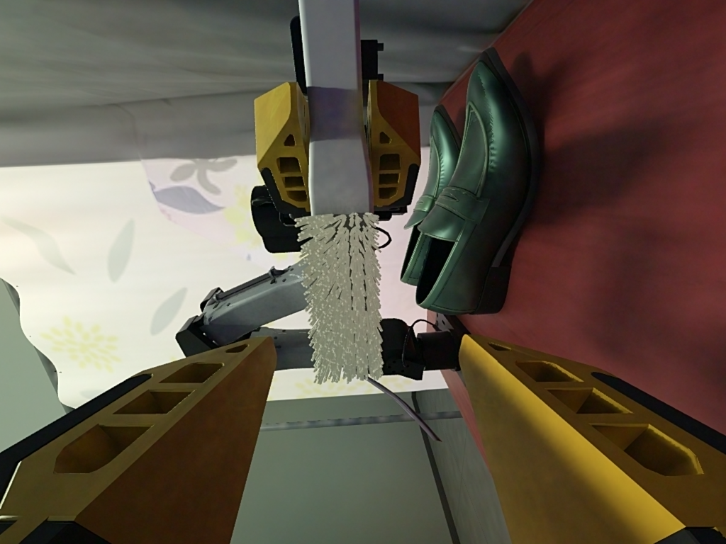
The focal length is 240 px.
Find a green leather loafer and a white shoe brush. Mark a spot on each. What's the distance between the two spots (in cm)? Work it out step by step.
Green leather loafer: pixel (466, 262), depth ≈ 27.6 cm
White shoe brush: pixel (352, 329), depth ≈ 12.1 cm
Offset in the image plane ≈ 12.8 cm
Depth offset = 27.6 - 12.1 = 15.5 cm
Straight-line distance = √(offset in the image plane² + depth offset²) = √(12.8² + 15.5²) = 20.1 cm
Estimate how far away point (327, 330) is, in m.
0.119
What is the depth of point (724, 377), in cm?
12.2
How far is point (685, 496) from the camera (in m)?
0.033
